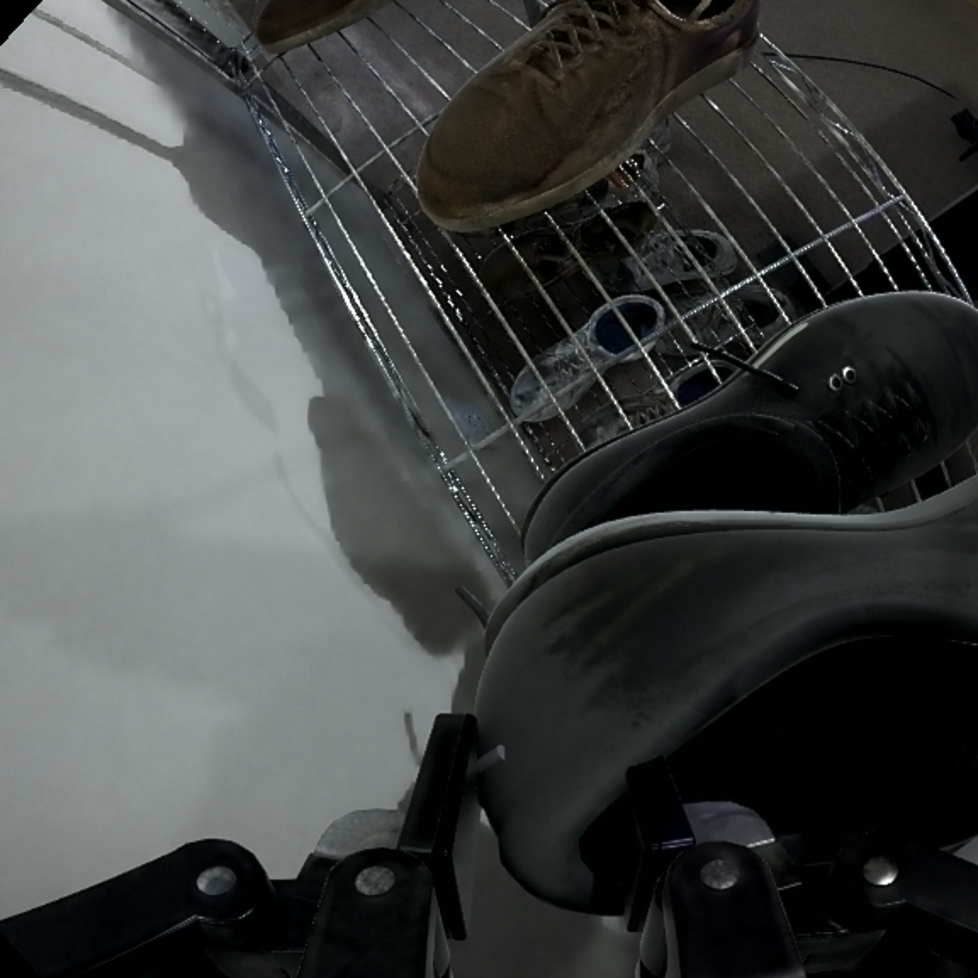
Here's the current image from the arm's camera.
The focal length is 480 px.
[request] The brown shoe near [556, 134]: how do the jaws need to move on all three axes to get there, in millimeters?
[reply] right by 12 millimetres, up by 234 millimetres and forward by 142 millimetres
